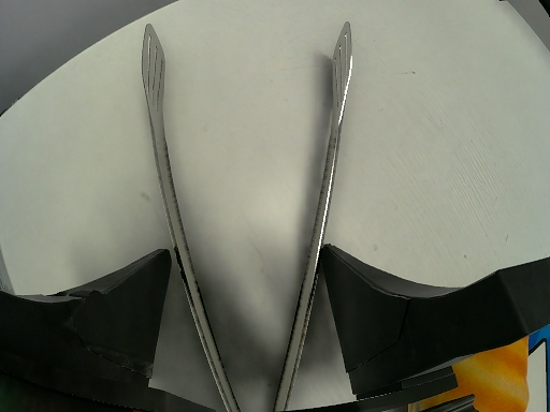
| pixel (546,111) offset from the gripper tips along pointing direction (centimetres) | 12.0 |
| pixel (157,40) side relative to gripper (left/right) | left |
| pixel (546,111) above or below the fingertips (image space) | above |
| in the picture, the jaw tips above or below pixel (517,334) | above |
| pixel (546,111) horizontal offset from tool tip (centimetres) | 34.7 to the right |
